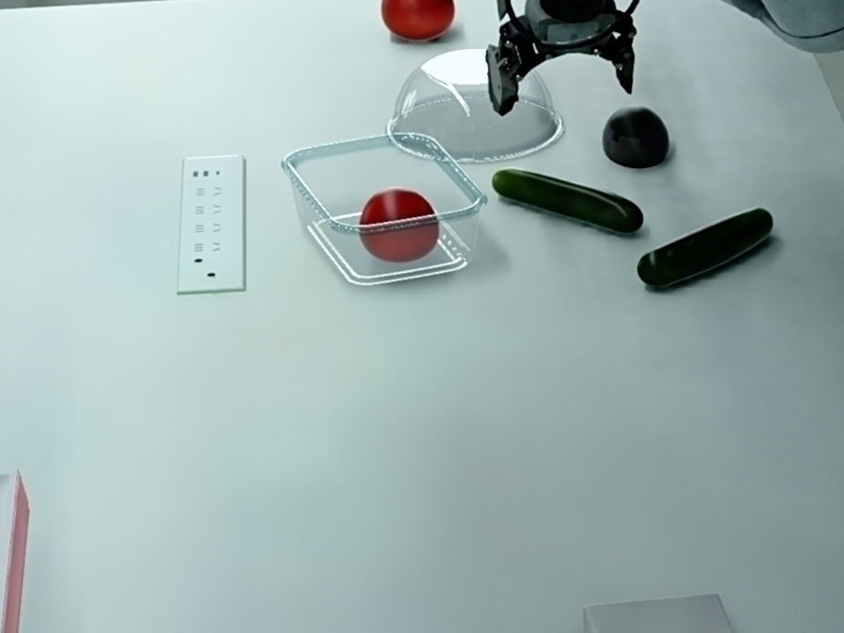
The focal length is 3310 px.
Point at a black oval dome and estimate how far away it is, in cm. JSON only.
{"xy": [644, 134], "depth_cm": 304.9}
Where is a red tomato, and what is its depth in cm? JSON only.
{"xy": [410, 11], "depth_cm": 335.1}
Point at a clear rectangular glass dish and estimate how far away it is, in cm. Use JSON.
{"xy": [367, 252], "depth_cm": 282.8}
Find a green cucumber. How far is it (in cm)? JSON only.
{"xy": [718, 241], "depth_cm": 282.3}
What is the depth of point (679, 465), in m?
2.525
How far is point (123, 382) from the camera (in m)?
2.710
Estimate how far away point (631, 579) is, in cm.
237.2
